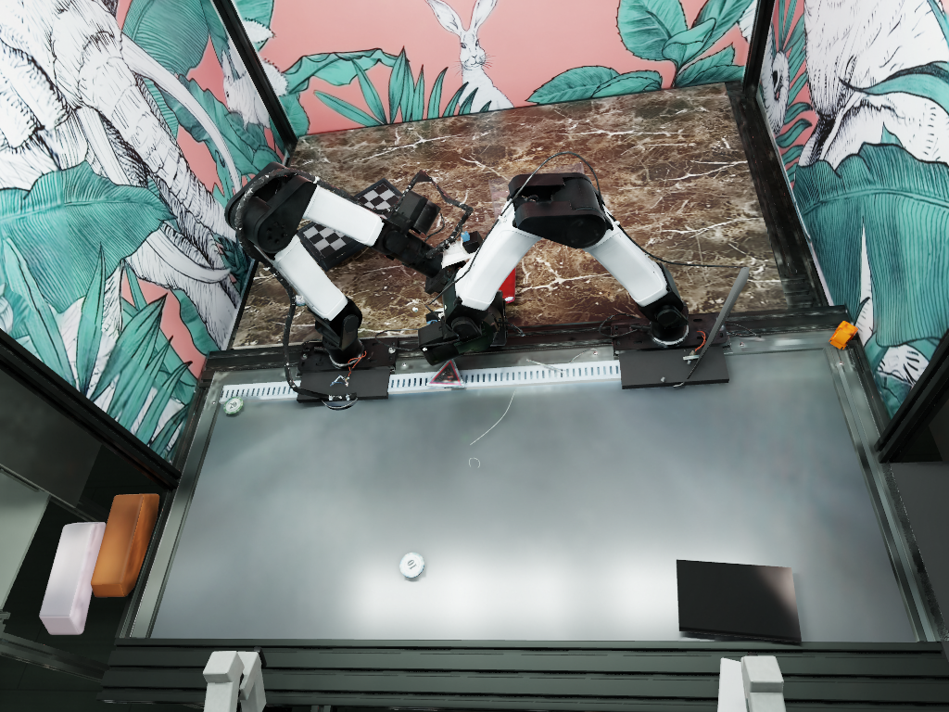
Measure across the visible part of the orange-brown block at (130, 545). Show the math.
True size ≈ 7.2 cm
Edges: (103, 538), (146, 550)
Size in pixels = √((146 - 103)² + (550 - 538)²) = 45 px
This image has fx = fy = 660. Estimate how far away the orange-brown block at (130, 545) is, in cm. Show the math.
Distance = focal length · true size / size in pixels = 660 · 7.2 / 45 = 105.6 cm
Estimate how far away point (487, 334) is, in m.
1.102
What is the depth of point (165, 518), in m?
1.172
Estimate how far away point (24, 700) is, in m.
1.803
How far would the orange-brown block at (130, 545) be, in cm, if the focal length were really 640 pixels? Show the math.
Distance = focal length · true size / size in pixels = 640 · 7.2 / 45 = 102.4 cm
